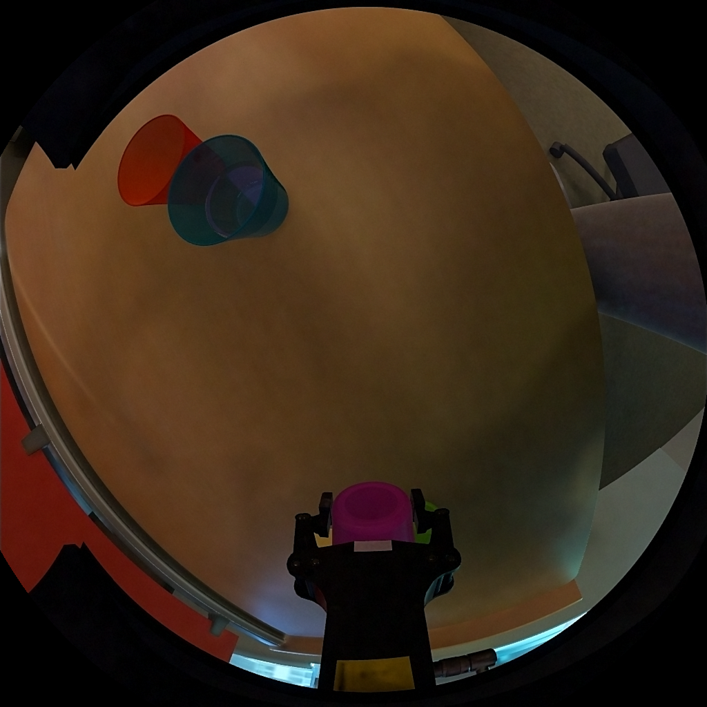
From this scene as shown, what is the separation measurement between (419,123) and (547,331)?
22.0cm

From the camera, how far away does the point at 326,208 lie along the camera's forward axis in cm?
20.7

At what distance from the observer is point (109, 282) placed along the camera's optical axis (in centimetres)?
24.4

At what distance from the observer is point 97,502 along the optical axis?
371 millimetres

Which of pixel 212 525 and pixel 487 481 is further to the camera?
pixel 212 525

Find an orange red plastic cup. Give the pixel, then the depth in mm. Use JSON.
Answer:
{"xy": [138, 175], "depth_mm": 150}

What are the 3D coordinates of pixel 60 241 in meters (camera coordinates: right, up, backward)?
(-0.452, 0.173, -0.231)

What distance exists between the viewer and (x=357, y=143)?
0.612 feet

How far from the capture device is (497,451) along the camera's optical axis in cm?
26.3

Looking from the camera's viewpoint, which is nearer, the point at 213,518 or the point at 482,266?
the point at 482,266

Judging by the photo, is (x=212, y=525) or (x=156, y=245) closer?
(x=156, y=245)

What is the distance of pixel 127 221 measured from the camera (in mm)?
220

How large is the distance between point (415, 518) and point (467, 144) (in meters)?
0.293

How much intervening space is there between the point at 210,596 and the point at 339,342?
2.665 ft

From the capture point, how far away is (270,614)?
49.6 centimetres

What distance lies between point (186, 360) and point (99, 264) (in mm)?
191

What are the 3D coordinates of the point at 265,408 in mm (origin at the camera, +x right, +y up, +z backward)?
(-90, -56, -271)

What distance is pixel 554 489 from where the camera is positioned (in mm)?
278

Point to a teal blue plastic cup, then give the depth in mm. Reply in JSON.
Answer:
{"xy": [213, 200], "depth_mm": 172}
